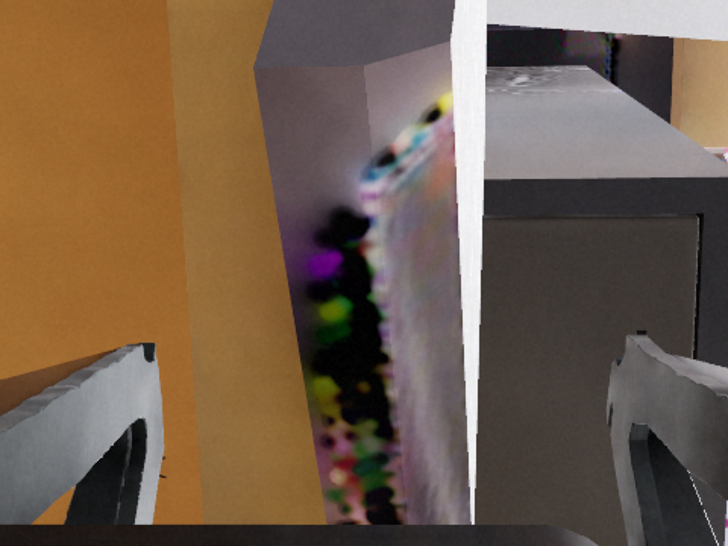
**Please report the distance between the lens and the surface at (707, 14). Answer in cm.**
40.5 cm

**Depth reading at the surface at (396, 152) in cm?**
14.2 cm

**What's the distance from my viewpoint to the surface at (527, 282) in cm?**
33.6 cm

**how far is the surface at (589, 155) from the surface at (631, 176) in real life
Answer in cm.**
4.4 cm

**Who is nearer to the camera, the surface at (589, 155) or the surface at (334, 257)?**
the surface at (334, 257)

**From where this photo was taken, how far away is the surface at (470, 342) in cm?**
18.6 cm

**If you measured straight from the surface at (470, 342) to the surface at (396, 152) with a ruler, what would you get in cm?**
5.3 cm

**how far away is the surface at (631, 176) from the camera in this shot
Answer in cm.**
32.8 cm

